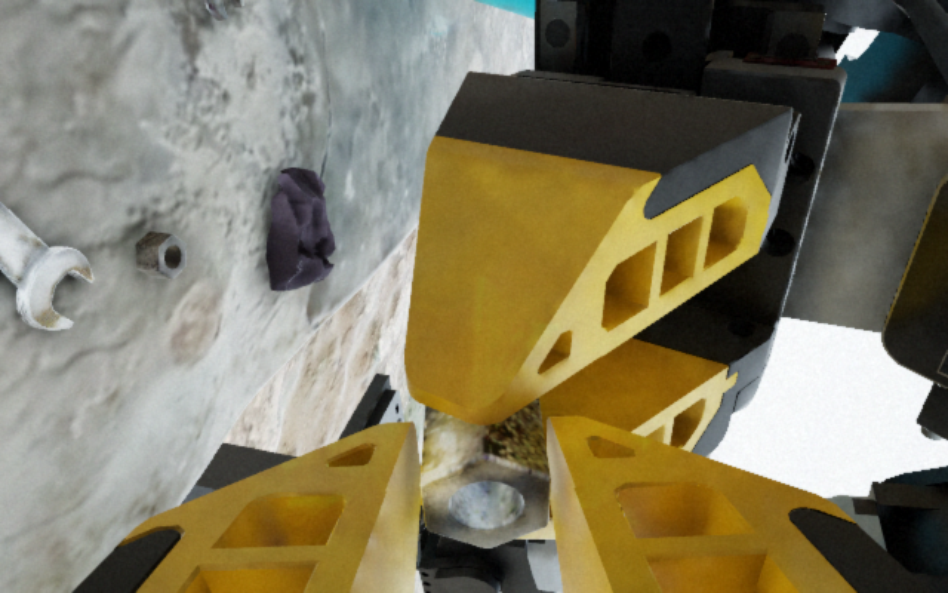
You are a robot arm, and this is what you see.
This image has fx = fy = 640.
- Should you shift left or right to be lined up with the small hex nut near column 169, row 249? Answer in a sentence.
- I'd say left.
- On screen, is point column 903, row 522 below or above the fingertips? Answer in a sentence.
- In the photo, point column 903, row 522 is below the fingertips.
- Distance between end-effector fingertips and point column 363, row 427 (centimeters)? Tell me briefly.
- roughly 41.6 cm
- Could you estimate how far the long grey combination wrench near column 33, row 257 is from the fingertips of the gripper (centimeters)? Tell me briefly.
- Around 19.6 cm, I'd say.
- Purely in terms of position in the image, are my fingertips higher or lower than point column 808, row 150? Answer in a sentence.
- The fingertips are lower in the image.
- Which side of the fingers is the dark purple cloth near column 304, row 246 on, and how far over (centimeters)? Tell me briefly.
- Probably 10.0 cm to the left.
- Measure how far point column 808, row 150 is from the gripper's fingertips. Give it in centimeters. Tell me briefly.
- 8.2 cm, roughly.
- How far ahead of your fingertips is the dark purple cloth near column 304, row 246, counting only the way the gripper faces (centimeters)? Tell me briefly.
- Something like 26.8 cm.
